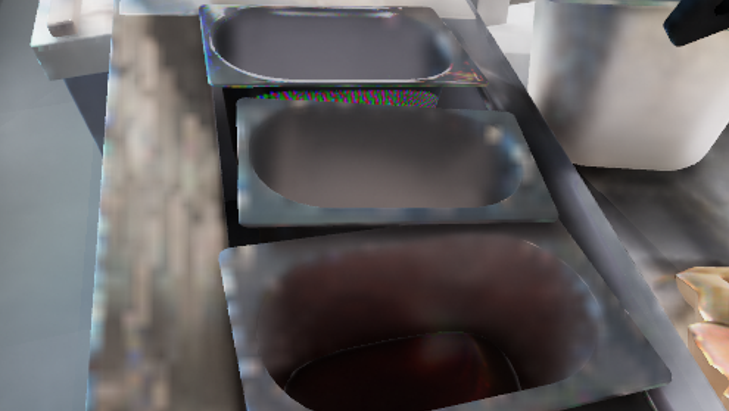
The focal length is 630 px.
Q: Tell me the depth offset from the spot at <103, 327> to the spot at <566, 89>. No need to be exact.
A: About 0.13 m further away.
Q: Can you tell how far the spot at <626, 100> is from the camera? No need to be exact.
A: It's 0.37 m away.
Q: Tell me the distance between the camera and the steel food pan at <430, 167>. No need to be exact.
A: Approximately 0.40 m.
